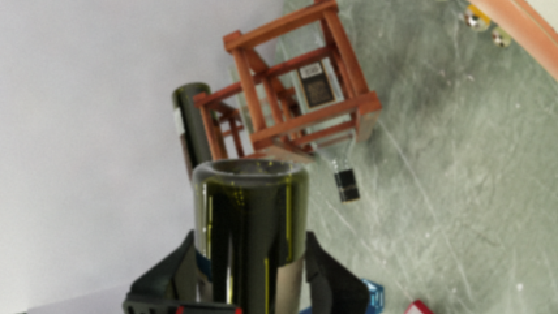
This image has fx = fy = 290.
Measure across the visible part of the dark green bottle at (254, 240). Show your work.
Physical size ≈ 6.7 cm
Edge pixels: (195, 240), (304, 240)
Size in pixels = 304 − 195 = 109 px
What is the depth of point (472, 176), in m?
0.297
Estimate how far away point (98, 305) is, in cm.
84.0
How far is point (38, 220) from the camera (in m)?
0.594
